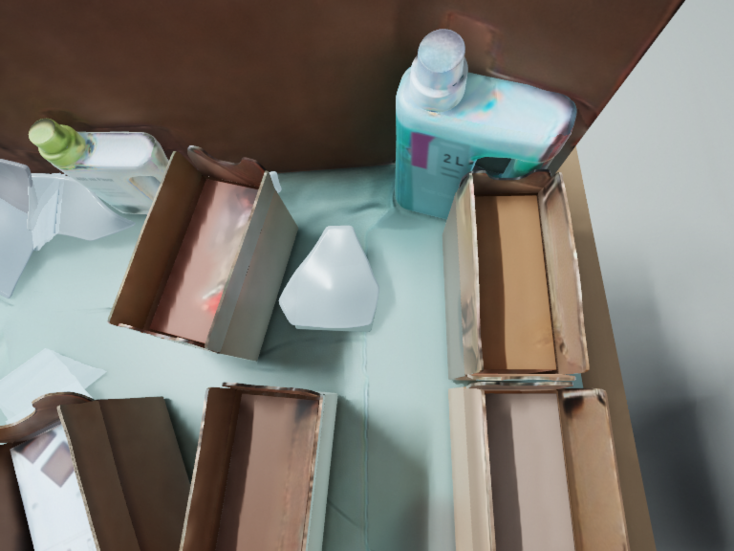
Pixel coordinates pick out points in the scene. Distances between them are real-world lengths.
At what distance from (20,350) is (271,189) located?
485 mm

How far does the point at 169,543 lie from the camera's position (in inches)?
18.55

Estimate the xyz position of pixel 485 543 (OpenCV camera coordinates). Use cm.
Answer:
(10.6, 24.0, 37.2)

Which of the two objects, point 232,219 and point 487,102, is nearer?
point 487,102

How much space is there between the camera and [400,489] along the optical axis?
54.9cm

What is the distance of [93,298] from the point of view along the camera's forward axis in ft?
2.131

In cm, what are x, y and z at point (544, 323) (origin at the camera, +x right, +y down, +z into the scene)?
(19.3, 5.3, 45.4)

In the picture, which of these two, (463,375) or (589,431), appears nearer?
(589,431)

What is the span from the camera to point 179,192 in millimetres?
498

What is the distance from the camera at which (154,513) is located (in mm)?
471

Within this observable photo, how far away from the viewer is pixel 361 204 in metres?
0.660

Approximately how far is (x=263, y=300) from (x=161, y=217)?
6.57 inches

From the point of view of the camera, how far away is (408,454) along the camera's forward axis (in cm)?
56.0

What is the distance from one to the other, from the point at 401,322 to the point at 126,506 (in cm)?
38.8

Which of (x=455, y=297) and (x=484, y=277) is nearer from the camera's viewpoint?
(x=484, y=277)

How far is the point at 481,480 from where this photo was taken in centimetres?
38.8

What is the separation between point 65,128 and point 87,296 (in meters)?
0.257
